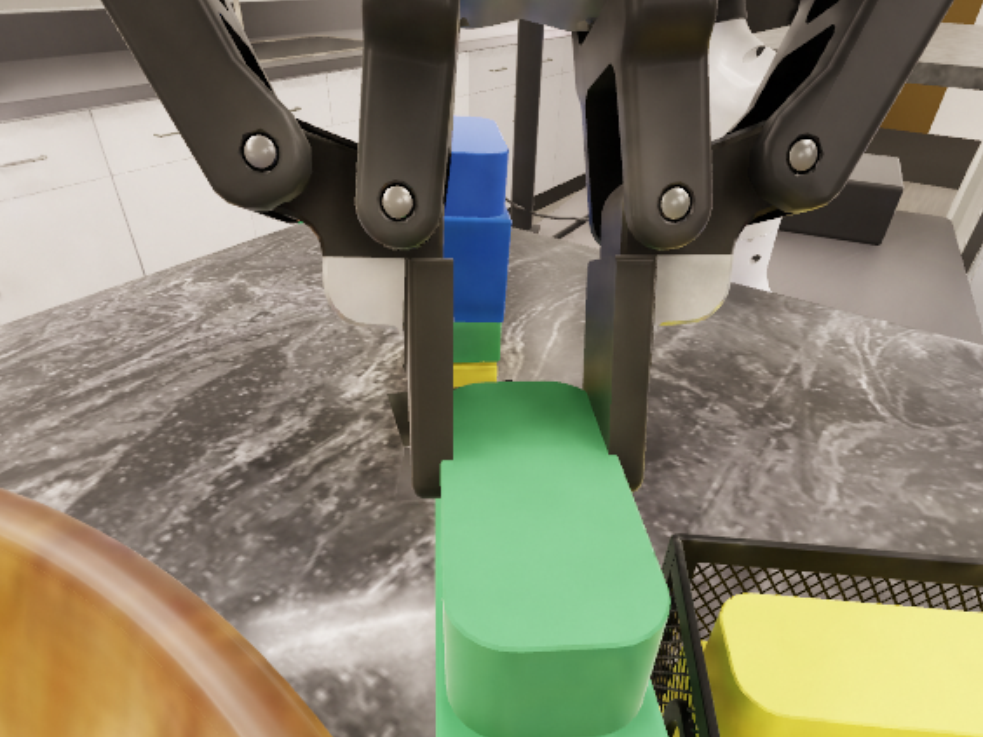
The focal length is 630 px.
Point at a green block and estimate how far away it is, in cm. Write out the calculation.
Pixel: (574, 626)
Endpoints: (435, 600), (671, 600)
Apparent span = 671 - 435 = 236 px
True span ≈ 2.9 cm
Distance from the camera = focal length * true span / apparent span = 630 * 2.9 / 236 = 7.7 cm
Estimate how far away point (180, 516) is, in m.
0.235
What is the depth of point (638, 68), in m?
0.084
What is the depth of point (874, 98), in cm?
8.7
